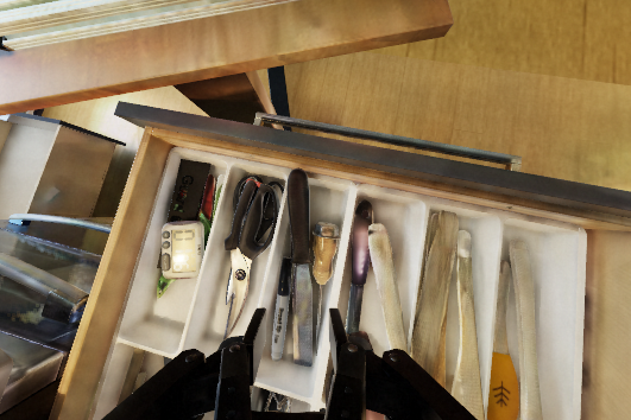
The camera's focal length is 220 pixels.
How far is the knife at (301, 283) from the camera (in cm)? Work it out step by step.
Real size: about 28.1 cm
Endpoints: (297, 167), (304, 365)
Size in pixels = sqrt((304 - 297)^2 + (365 - 167)^2) = 198 px
Distance = focal length * real size / size in pixels = 220 * 28.1 / 198 = 31.2 cm
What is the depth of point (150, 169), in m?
0.311
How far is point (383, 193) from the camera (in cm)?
30.7
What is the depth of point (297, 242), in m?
0.302
